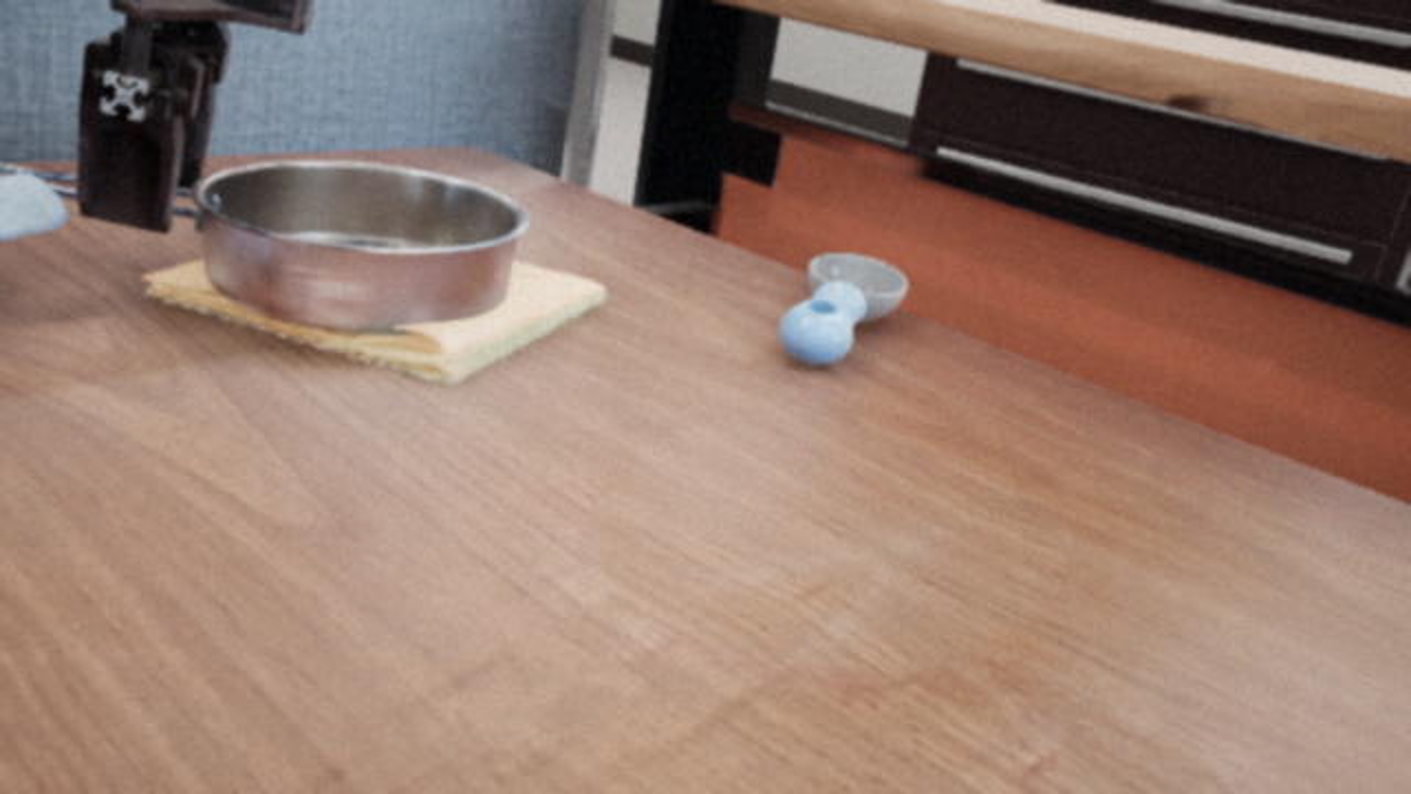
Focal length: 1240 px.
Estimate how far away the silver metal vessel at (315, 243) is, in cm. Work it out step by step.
Actual size ≈ 9.0 cm
Endpoints: (196, 233), (513, 262)
Size in the image = √((513 - 196)² + (262 - 233)²) = 318 px
Distance = focal length × actual size / size in the image = 1240 × 9.0 / 318 = 35.1 cm
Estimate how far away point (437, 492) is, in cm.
28.2
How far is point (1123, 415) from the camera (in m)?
0.405
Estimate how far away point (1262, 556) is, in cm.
32.1
